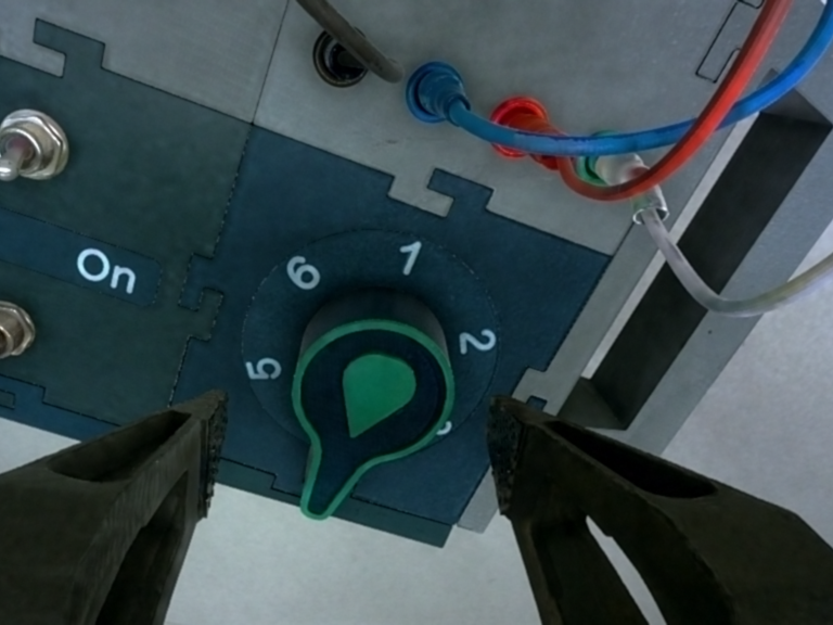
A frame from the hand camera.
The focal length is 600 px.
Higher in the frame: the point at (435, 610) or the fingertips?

the fingertips

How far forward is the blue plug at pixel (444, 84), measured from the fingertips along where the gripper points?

18 mm

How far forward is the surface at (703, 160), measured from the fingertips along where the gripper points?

36 mm

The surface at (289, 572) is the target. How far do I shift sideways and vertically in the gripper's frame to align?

left by 30 mm and down by 182 mm

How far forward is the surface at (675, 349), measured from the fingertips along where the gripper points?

38 mm

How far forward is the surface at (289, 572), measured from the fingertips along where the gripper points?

124 mm

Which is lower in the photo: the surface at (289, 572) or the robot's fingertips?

the surface at (289, 572)

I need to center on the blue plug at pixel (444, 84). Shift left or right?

right

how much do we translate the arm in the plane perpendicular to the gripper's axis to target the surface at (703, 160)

right by 85 mm and up by 57 mm

